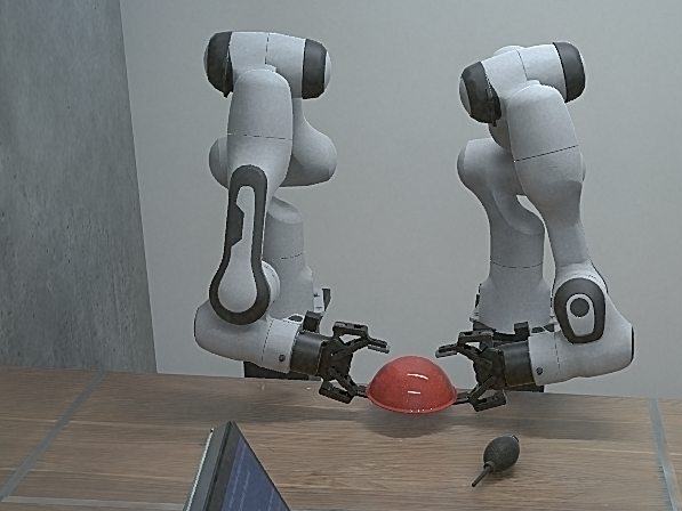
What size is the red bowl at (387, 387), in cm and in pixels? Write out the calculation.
Real size ≈ 14.9 cm
Edge pixels: (367, 384), (452, 384)
Apparent size = 452 - 367 = 85 px
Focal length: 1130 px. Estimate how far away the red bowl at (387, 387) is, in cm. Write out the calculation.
Depth = focal length · real size / apparent size = 1130 · 14.9 / 85 = 198.1 cm
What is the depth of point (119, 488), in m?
1.768
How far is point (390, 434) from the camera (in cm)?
195.0
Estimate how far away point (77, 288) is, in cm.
258.2
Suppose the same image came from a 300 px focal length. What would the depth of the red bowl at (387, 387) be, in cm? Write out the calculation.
Depth = focal length · real size / apparent size = 300 · 14.9 / 85 = 52.6 cm
